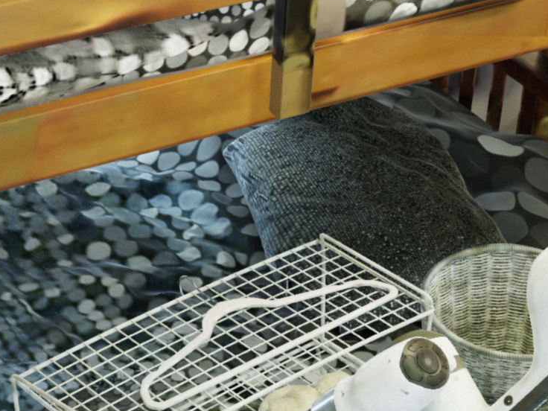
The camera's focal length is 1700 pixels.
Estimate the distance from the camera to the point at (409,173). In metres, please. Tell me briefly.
Approximately 3.11m.
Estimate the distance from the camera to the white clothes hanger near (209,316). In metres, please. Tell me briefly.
Approximately 2.38m.
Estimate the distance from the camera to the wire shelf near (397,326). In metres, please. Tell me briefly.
Approximately 2.38m.
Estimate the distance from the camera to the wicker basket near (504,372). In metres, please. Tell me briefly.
Approximately 2.50m.
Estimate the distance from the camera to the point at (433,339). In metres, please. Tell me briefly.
Approximately 2.16m.
